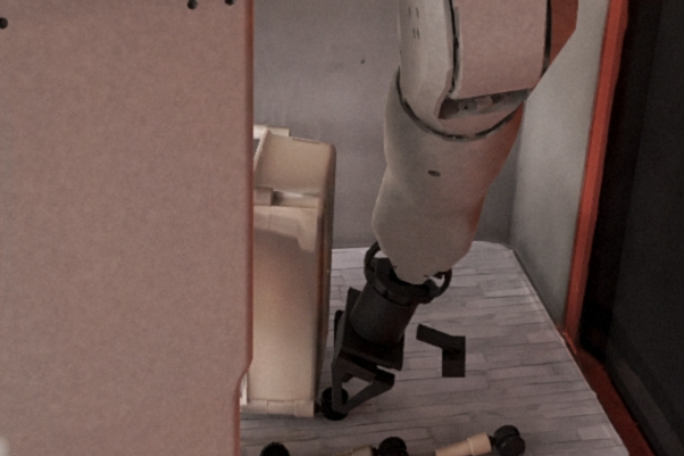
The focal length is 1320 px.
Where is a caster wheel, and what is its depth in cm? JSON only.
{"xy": [514, 444], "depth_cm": 134.8}
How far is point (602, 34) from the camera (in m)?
1.427
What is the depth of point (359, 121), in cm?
166.9
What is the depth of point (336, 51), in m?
1.616
